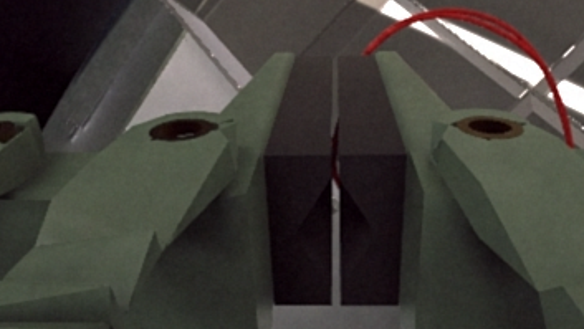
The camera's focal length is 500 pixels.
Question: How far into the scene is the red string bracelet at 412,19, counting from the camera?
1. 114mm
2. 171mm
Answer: 1.

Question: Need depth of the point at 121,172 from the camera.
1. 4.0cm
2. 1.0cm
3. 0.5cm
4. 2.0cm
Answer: 1.

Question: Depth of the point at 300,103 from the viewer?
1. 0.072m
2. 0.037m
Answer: 1.

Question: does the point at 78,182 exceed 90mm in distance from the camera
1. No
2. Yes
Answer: 1.

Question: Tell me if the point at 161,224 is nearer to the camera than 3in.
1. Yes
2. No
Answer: 1.

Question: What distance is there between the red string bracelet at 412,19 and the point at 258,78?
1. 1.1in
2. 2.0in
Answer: 2.

